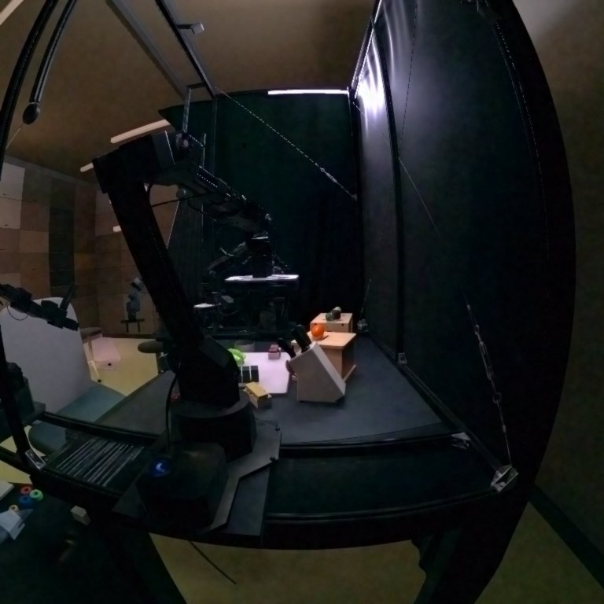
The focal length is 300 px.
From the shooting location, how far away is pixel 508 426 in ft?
1.151

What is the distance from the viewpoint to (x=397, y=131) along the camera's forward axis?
2.620 feet

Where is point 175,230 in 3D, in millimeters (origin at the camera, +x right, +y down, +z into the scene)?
(-605, -341, 1344)

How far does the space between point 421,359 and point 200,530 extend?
25.46 inches

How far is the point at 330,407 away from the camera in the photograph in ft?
2.126

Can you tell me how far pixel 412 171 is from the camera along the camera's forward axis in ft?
2.384

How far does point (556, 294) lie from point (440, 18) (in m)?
0.595

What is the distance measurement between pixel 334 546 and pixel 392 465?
0.524 ft

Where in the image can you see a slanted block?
[325,384]

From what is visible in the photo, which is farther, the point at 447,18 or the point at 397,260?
the point at 397,260

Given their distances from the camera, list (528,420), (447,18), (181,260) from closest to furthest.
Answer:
(528,420) < (447,18) < (181,260)

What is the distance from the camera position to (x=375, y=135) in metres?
1.058

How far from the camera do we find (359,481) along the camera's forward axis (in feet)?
1.284

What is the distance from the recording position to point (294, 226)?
1.461 meters

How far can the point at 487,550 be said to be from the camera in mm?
325

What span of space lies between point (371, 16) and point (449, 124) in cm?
75.7

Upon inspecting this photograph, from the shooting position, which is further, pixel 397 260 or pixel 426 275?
pixel 397 260

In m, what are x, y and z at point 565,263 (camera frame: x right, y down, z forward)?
(0.299, -0.044, 0.252)
